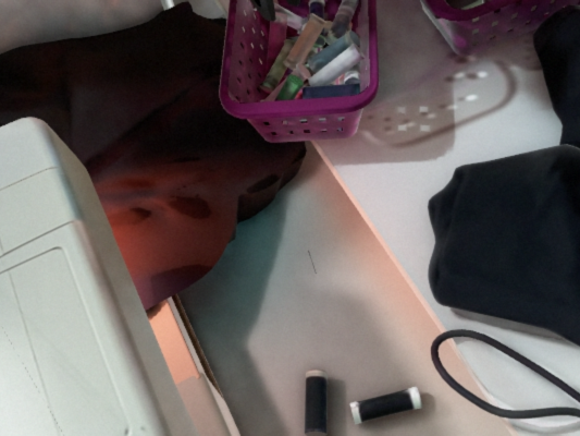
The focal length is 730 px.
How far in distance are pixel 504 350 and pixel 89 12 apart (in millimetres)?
546

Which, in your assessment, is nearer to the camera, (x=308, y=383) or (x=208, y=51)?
(x=308, y=383)

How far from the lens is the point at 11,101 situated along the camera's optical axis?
0.713m

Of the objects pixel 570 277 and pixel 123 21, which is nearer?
pixel 570 277

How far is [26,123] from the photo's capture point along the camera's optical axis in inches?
18.76

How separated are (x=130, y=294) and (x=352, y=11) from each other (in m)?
0.391

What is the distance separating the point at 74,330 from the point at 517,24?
1.665ft

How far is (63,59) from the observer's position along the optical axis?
75.5 cm

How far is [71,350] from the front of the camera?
38.6 centimetres

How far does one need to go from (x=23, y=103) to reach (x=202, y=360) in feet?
1.000

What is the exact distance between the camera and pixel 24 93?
2.353ft

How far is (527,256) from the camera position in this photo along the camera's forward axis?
1.775 feet

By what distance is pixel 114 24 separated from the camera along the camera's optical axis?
2.666ft

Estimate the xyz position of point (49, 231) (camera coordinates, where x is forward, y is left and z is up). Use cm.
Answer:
(42.8, 14.1, -0.8)

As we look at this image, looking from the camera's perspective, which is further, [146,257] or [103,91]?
[103,91]

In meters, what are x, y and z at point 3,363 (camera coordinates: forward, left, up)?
(0.388, 0.152, -0.077)

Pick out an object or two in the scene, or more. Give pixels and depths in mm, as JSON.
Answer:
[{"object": "orange-brown spool", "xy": [316, 26], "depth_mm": 676}, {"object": "light grey spool", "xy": [324, 79], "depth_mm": 663}, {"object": "black thread spool", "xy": [311, 409], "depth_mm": 615}]

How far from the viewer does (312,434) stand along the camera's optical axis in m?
0.614
